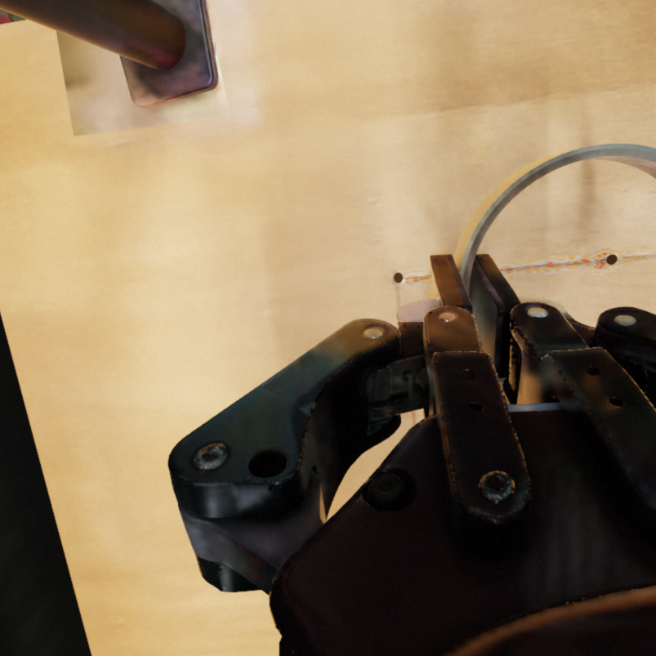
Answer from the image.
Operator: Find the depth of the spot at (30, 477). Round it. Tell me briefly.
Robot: 45 centimetres or so.
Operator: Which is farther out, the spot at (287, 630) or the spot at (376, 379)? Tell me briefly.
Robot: That would be the spot at (376, 379).
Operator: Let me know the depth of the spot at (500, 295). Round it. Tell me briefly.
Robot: The camera is 14 centimetres from the spot at (500, 295).
